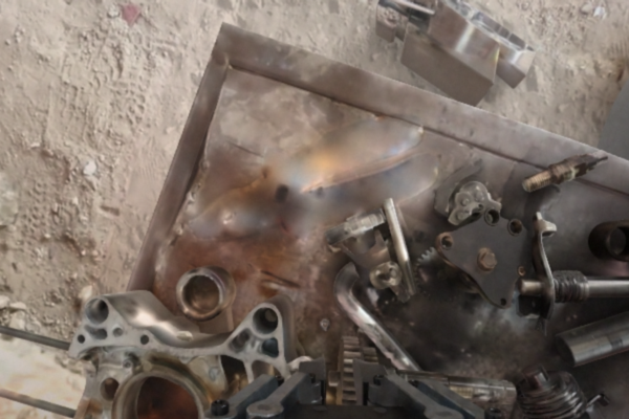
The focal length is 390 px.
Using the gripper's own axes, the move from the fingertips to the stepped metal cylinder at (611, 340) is 0.191 m right, 0.002 m up and 0.054 m forward.
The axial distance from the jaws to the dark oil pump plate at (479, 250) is 0.056 m.
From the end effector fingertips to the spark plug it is 0.223 m.
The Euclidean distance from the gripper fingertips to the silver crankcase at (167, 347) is 0.120 m.
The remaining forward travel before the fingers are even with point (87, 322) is 0.039 m.
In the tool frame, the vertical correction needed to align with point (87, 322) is 0.014 m up.
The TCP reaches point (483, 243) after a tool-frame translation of 0.106 m right, 0.069 m up and 0.058 m forward.
